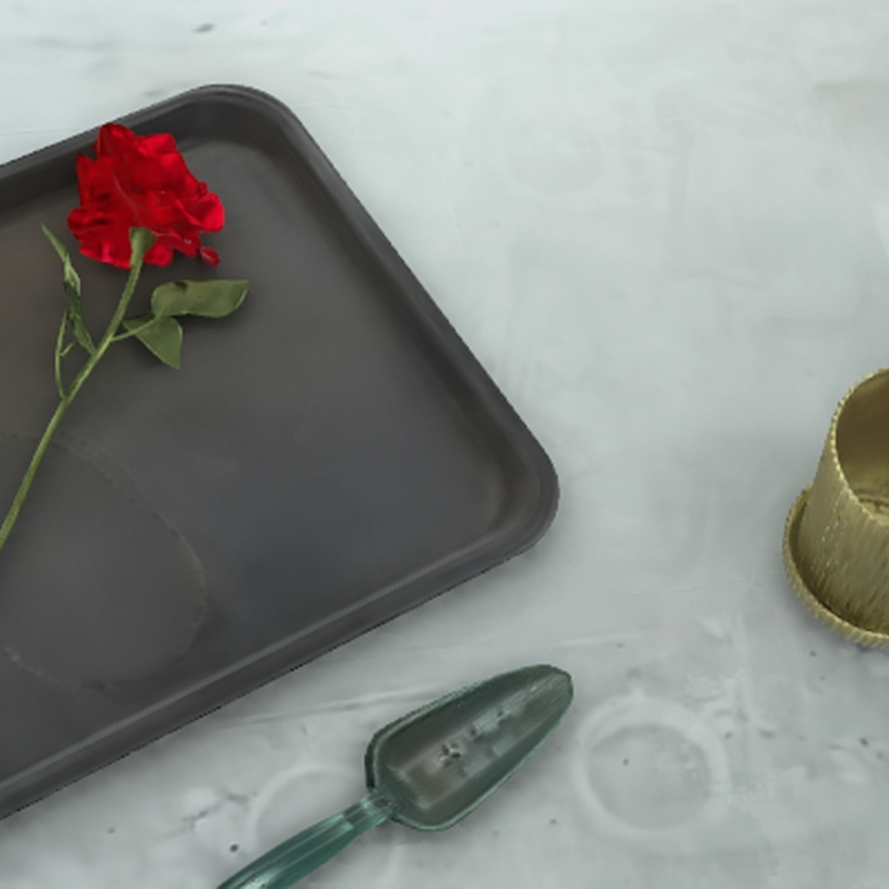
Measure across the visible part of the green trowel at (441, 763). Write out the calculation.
Physical size ≈ 15.0 cm
Opposite edges: (262, 853), (573, 698)
Apparent size = √((573 - 262)² + (853 - 698)²) = 347 px
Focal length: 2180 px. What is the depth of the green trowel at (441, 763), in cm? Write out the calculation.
Distance from the camera = focal length × physical size / apparent size = 2180 × 15.0 / 347 = 94.2 cm
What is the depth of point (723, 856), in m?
0.927
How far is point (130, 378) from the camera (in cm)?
102.1
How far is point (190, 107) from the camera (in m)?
1.089
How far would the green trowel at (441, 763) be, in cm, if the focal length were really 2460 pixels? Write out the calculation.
Distance from the camera = focal length × physical size / apparent size = 2460 × 15.0 / 347 = 106.3 cm
